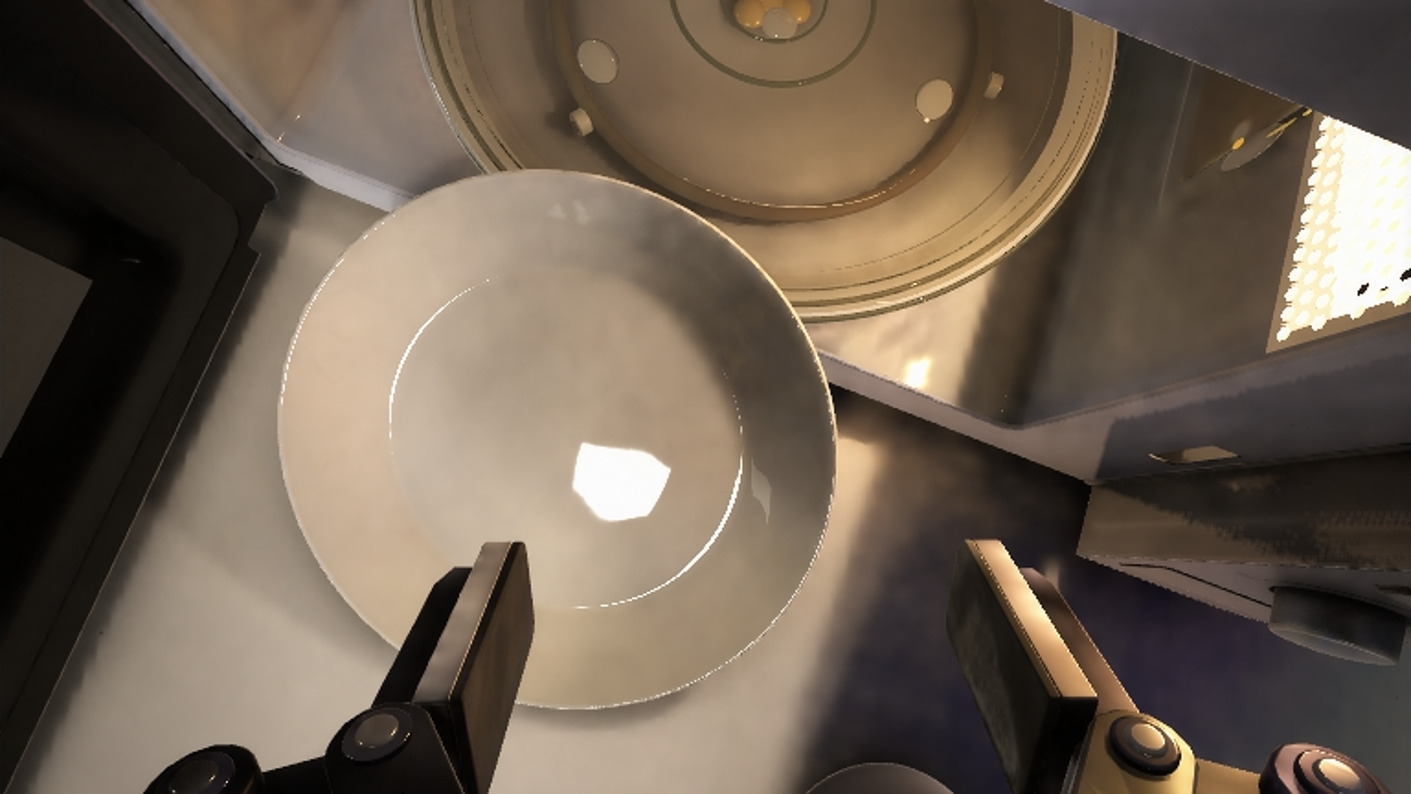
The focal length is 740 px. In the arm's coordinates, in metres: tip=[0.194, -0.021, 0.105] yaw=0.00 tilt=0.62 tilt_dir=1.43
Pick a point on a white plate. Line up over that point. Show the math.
White plate: pixel (662, 464)
Where the gripper would land: (688, 542)
Gap right in the picture ≈ -0.011 m
Gap up in the picture ≈ 0.027 m
Picture right, in the arm's axes = (cos(yaw), sin(yaw)) = (cos(0.00), sin(0.00)) = (1.000, 0.000)
Picture up, in the arm's axes = (-sin(yaw), cos(yaw)) = (0.000, 1.000)
Move = gap right × picture right + gap up × picture up = -0.011 × (1.000, 0.000) + 0.027 × (0.000, 1.000) = (-0.011, 0.027) m
New position = tip + move = (0.194, -0.021) + (-0.011, 0.027) = (0.183, 0.006) m
Distance to move = √((-0.011)² + 0.027²) = 0.029 m
Lined up before the move (within 0.02 m)? 0.029 ≥ 0.02, so no
